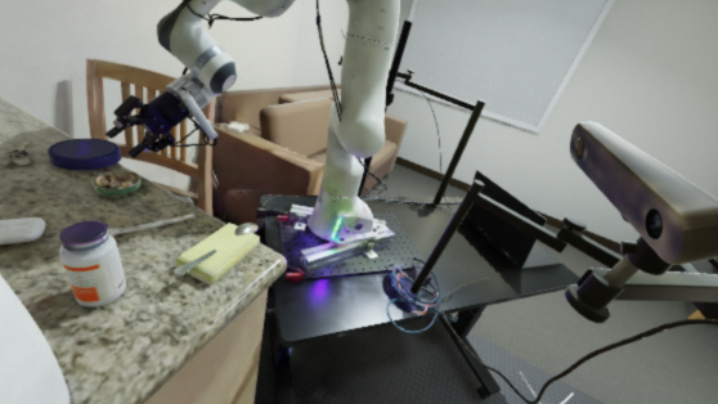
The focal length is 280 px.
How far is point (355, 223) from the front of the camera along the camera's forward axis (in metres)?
0.83

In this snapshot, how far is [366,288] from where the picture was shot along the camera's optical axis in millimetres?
798

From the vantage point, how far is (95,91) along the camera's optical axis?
103.1cm

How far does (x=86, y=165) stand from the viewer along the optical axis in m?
0.58

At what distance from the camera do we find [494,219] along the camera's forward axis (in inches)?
43.93

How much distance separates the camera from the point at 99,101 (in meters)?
1.05

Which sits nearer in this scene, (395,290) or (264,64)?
(395,290)

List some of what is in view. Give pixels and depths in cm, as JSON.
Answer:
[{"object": "keys", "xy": [19, 160], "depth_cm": 54.8}, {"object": "yellow sponge", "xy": [238, 246], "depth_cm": 48.0}, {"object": "white pill box", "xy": [22, 229], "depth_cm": 40.4}, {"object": "pill bottle", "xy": [103, 275], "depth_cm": 34.5}]

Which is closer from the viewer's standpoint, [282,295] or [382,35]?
[382,35]

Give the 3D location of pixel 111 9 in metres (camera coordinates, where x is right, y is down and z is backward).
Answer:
(-0.954, -0.741, -1.057)

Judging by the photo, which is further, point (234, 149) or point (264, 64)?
point (264, 64)

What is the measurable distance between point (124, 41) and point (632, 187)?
5.344ft

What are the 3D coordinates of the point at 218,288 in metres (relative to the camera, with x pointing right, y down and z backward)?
(-0.213, 0.130, -0.425)

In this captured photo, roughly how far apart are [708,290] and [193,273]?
2.065 feet

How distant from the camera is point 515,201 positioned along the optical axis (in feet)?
3.29

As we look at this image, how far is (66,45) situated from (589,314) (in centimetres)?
160.5

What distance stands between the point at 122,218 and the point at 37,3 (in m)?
1.00

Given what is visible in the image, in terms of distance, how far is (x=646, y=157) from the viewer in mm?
215
